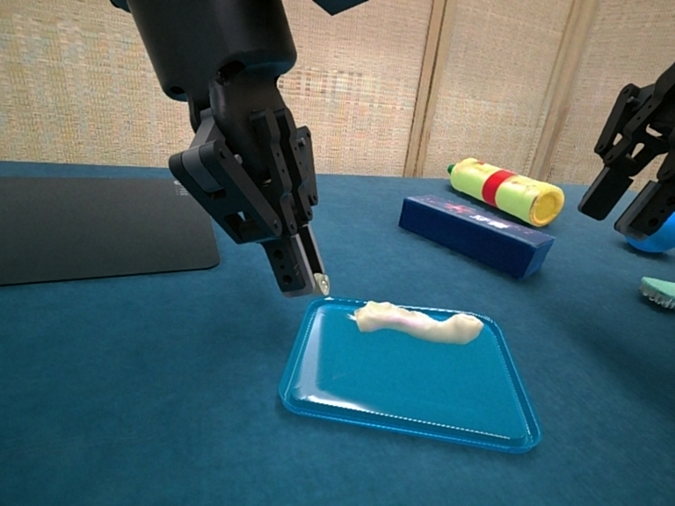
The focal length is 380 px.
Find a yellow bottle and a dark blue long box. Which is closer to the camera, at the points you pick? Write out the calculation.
Yellow bottle: pixel (497, 191), depth ≈ 57.7 cm
Dark blue long box: pixel (472, 227), depth ≈ 39.7 cm
Depths: 39.7 < 57.7
Answer: dark blue long box
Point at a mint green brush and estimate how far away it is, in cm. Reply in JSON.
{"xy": [655, 292], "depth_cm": 35.1}
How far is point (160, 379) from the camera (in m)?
0.205
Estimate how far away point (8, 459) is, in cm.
15.7
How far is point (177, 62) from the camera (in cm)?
17.3
